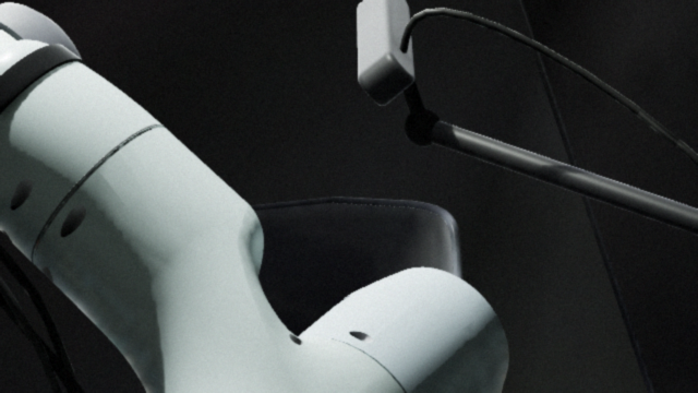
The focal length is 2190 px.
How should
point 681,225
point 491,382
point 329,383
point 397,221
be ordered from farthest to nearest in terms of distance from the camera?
point 397,221 → point 681,225 → point 491,382 → point 329,383

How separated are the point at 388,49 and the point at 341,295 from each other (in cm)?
89.2

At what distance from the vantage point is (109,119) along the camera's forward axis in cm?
124.1

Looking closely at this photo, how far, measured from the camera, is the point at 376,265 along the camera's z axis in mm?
2401

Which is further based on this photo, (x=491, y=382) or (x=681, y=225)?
(x=681, y=225)

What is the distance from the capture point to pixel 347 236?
2438 mm

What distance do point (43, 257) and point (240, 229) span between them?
11.5 centimetres

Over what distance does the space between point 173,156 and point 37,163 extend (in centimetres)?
7.7

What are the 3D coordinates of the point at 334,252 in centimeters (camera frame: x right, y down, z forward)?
(-1.7, 6.3, 245.9)

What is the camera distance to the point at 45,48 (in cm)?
126.4

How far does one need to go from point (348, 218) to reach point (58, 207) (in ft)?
4.004

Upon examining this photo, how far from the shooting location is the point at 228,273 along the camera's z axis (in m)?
1.207

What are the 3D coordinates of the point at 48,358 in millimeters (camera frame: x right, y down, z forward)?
(-168, 91, 1225)

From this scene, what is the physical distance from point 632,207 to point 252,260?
1.489 feet

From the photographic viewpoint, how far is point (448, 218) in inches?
90.10

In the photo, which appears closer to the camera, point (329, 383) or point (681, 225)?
point (329, 383)

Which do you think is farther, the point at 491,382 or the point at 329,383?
the point at 491,382

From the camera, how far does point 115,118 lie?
4.080 feet

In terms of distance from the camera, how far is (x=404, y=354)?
1.220 meters

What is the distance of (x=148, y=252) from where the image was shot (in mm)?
1212

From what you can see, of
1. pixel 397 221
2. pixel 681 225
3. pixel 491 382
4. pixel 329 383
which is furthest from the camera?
pixel 397 221

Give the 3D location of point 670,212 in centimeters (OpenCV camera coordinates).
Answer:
(23.2, 1.1, 158.0)

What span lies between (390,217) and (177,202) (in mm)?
1159
